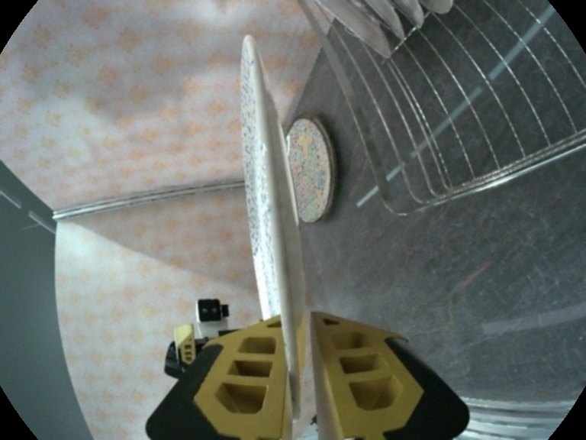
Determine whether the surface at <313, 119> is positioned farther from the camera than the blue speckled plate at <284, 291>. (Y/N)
Y.
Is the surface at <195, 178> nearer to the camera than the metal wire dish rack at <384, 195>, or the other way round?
metal wire dish rack at <384, 195>
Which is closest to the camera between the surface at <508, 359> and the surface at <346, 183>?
surface at <508, 359>
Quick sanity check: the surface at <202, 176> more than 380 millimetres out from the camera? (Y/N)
Y.
